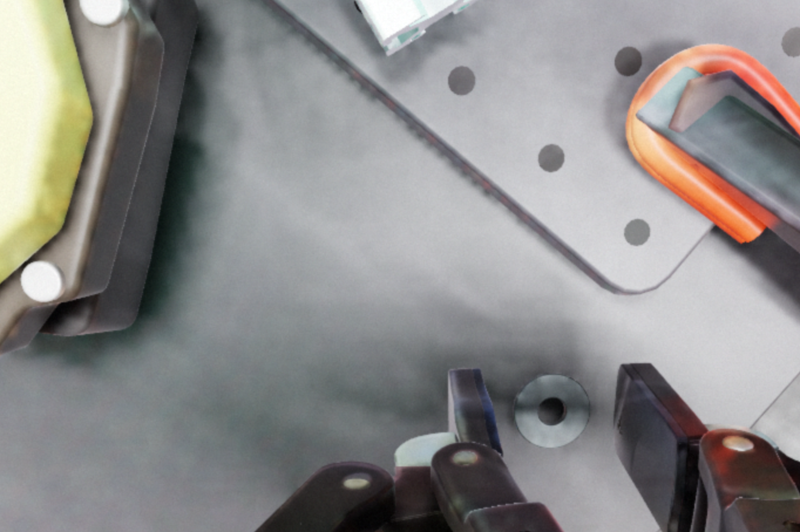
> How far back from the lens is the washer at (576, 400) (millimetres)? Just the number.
191
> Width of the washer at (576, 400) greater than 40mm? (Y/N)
N
